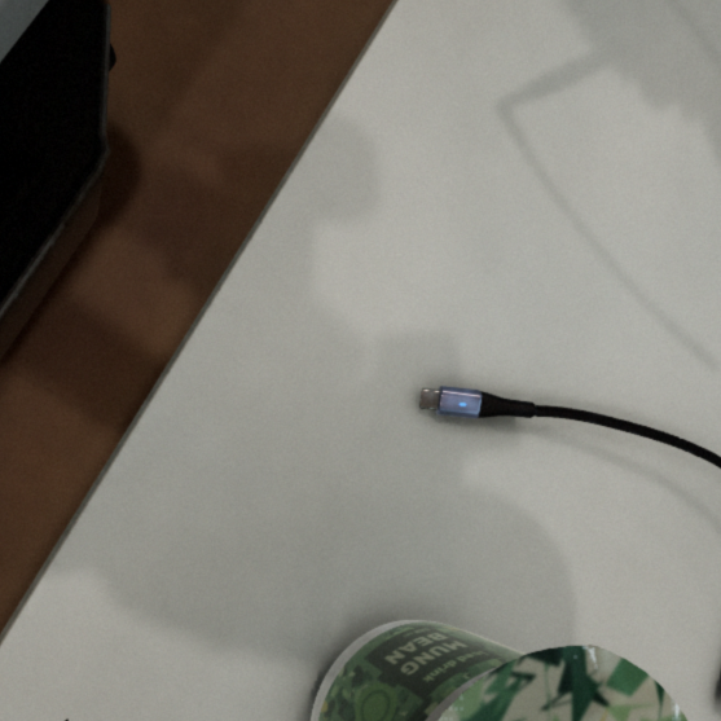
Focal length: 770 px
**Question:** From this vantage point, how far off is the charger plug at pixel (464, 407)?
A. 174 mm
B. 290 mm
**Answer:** B.

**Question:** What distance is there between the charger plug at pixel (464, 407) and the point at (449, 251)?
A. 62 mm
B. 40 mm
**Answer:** A.

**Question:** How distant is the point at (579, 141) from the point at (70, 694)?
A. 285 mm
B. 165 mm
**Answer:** A.

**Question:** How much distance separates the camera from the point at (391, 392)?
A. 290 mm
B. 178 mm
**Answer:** A.

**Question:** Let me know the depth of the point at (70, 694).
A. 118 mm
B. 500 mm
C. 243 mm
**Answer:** C.

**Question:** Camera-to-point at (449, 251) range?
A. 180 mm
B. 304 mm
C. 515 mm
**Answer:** B.

